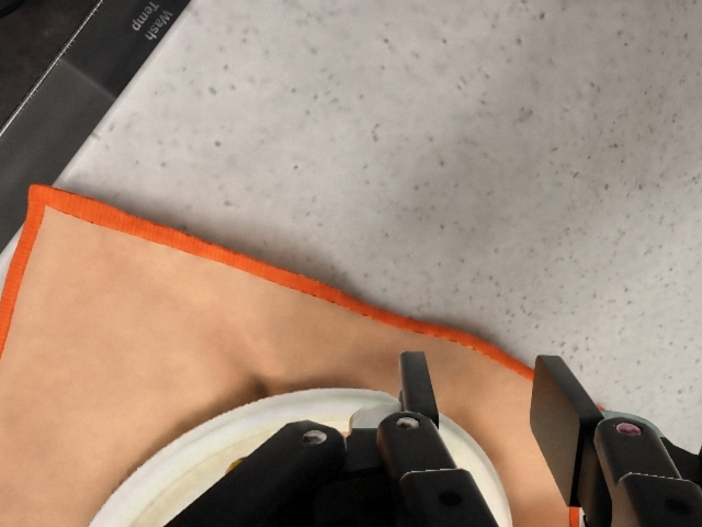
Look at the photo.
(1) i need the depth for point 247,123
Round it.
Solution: 8 inches
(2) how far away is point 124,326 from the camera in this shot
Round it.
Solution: 8 inches
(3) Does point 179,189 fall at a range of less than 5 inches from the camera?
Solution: no
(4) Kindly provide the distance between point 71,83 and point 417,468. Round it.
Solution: 8 inches
